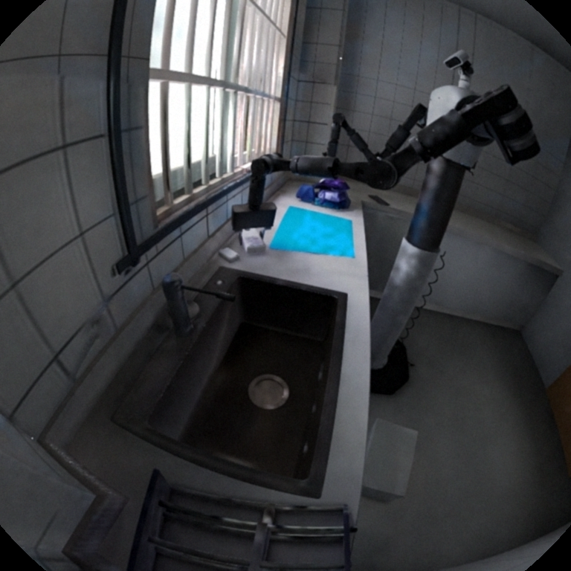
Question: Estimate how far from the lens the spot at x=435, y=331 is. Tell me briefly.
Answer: Close to 1.74 m.

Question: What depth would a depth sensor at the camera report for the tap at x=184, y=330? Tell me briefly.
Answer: Depth: 0.54 m.

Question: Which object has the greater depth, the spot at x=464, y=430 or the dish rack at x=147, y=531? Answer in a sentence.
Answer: The spot at x=464, y=430 lies farther out.

